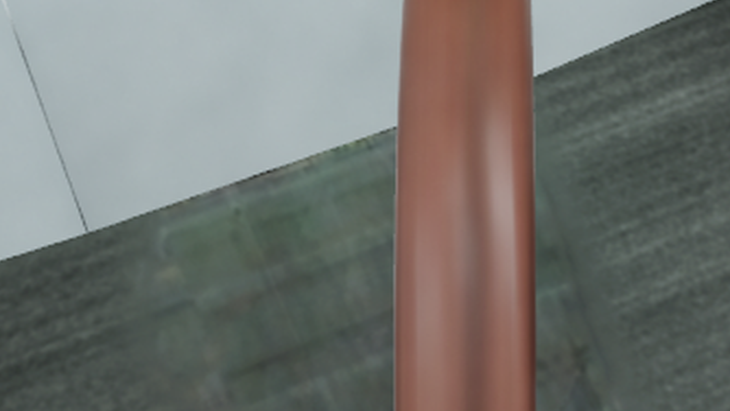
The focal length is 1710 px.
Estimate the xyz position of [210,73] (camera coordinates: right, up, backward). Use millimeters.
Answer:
(-130, 112, -1456)

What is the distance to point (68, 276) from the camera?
5.118 ft

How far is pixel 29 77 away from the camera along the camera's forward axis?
1.385m

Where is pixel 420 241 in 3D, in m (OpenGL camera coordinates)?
(0.005, -0.003, -0.157)

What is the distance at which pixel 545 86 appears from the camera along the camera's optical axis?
1.635 m

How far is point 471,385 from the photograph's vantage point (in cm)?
15.6

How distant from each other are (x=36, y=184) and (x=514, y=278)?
54.19 inches

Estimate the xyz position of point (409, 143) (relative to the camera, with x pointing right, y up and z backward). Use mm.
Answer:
(4, 6, -159)

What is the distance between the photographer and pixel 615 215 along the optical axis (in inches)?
61.33

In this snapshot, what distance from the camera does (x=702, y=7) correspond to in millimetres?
1672

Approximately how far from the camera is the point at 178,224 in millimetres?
1581

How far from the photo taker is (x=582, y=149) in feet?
5.235

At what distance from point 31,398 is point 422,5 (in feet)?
4.521

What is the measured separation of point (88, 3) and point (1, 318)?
0.345 m

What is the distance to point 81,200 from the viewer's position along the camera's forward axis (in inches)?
60.60
